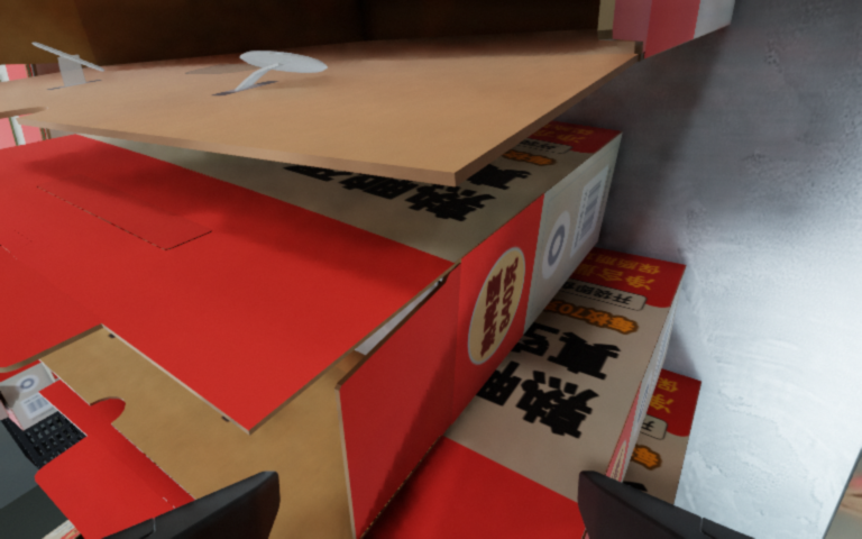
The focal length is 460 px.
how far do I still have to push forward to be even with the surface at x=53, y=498 About 62 mm, forward only.
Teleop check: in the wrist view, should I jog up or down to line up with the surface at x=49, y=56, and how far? 141 mm up in the wrist view.
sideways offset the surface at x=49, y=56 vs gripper About 190 mm to the left.
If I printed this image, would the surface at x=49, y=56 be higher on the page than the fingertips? Yes.
